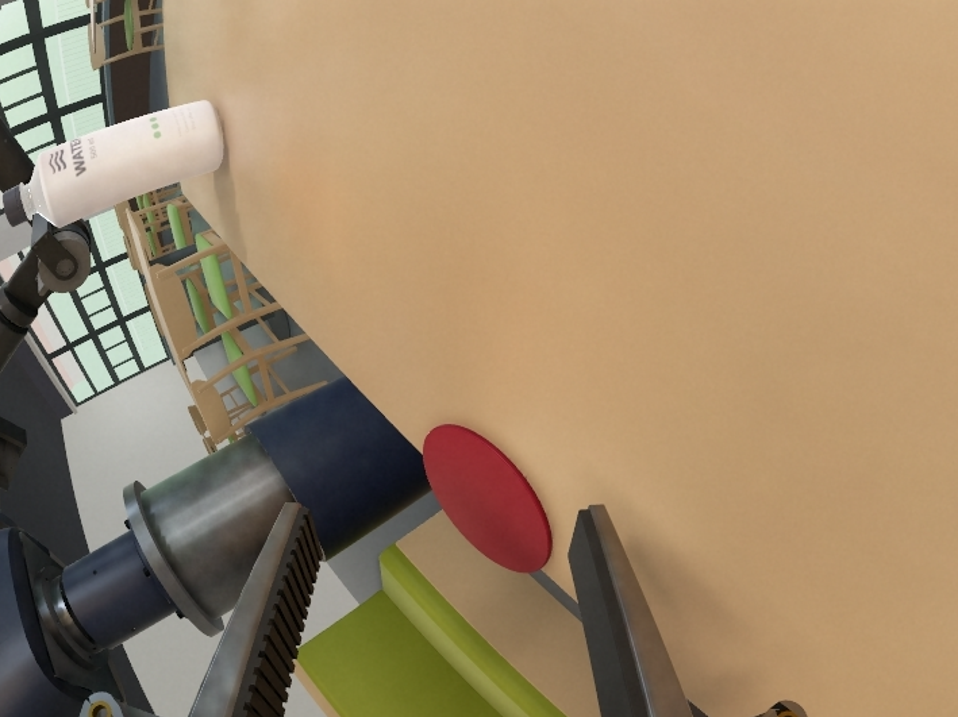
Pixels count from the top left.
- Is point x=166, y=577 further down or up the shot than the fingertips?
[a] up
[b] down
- [b] down
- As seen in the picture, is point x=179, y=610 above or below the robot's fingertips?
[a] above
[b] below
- [b] below
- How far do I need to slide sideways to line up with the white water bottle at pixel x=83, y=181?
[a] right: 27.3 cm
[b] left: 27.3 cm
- [b] left: 27.3 cm
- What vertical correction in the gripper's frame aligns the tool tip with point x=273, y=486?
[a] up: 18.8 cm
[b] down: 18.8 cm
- [b] down: 18.8 cm
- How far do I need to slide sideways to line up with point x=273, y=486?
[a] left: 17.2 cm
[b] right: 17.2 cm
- [a] left: 17.2 cm
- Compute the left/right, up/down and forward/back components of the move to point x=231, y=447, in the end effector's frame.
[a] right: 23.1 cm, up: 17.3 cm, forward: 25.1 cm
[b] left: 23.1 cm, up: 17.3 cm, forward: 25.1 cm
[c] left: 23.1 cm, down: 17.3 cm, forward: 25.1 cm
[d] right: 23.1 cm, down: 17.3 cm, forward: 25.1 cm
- [c] left: 23.1 cm, down: 17.3 cm, forward: 25.1 cm
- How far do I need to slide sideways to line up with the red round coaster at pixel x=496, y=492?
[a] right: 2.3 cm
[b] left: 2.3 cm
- [a] right: 2.3 cm
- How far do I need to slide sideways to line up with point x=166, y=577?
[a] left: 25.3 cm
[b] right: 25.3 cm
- [a] left: 25.3 cm
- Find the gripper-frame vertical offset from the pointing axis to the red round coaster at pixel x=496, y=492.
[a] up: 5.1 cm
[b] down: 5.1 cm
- [b] down: 5.1 cm
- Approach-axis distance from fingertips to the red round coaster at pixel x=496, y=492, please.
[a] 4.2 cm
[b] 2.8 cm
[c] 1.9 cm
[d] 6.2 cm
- [d] 6.2 cm
